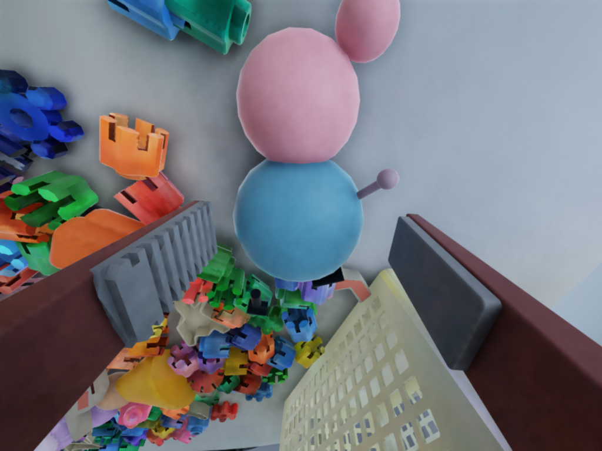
Tell me which of pixel (260, 196) and pixel (213, 263) is more distant from the lens.
Answer:
The more distant is pixel (213, 263).
I need to know which of pixel (174, 362) and pixel (50, 130) is farther from the camera.
Answer:
Pixel (174, 362) is further.
Quick one: depth of pixel (72, 135)? Round it.
Answer:
Estimated at 3 inches.
what depth is pixel (155, 386) at
Round it.
Answer:
The camera is 5 inches from pixel (155, 386).
need distance pixel (213, 263) to pixel (260, 196)
Round it.
Answer:
Roughly 2 inches in a straight line.
is the camera less than 2 inches away from pixel (301, 160)
Answer:
no
How far is pixel (72, 135) to pixel (174, 362)? Round it.
Answer:
Straight line: 5 inches.
need distance pixel (301, 160) to pixel (50, 130)
Round it.
Answer:
Straight line: 3 inches.
